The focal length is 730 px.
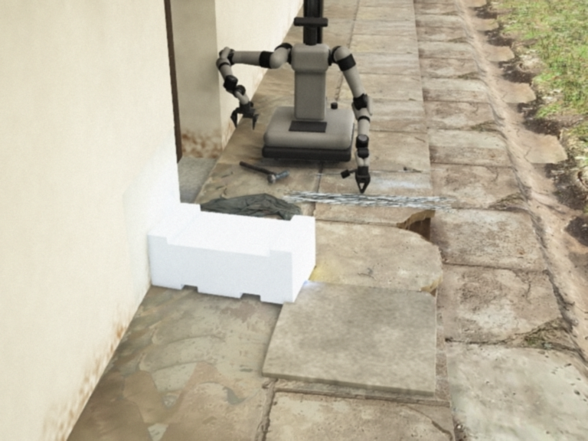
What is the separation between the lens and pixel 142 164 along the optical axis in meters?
2.79

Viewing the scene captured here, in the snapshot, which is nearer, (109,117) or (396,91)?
(109,117)

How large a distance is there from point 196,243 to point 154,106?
0.57 metres

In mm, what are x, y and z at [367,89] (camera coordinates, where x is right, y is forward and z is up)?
(522, 5212, 933)

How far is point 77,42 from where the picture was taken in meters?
2.13

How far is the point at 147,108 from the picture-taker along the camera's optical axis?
280.4cm

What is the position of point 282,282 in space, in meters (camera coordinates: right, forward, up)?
(-0.045, 2.791, -0.239)

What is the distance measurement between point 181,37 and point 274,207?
3.607ft

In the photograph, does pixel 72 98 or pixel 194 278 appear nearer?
pixel 72 98

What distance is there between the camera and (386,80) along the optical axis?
540.4 cm

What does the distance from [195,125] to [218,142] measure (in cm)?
16.1

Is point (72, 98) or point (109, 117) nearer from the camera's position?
point (72, 98)

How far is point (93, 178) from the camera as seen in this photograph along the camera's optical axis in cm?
231.2

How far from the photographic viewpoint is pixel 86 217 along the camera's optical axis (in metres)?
2.27

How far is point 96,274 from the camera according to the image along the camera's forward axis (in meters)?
2.38

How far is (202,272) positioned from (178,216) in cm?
29.7

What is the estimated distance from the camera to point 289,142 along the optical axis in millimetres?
3923

